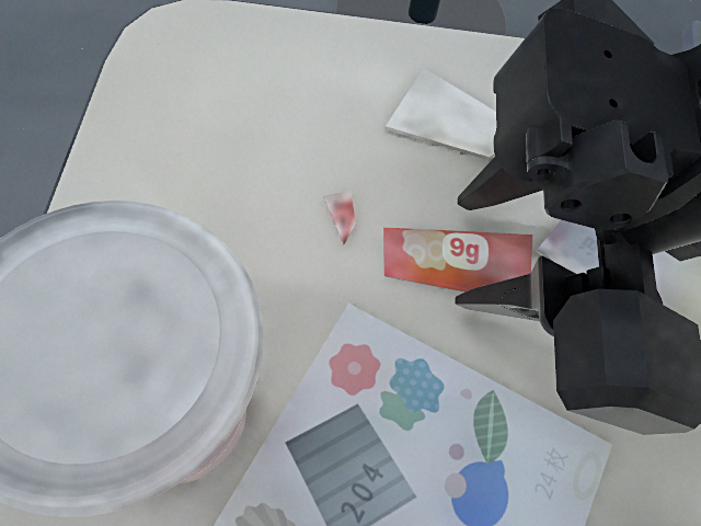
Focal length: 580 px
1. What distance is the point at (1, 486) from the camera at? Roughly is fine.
6 in
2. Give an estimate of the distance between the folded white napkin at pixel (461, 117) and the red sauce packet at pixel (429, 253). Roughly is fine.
4 in
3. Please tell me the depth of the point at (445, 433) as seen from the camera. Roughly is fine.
11 in
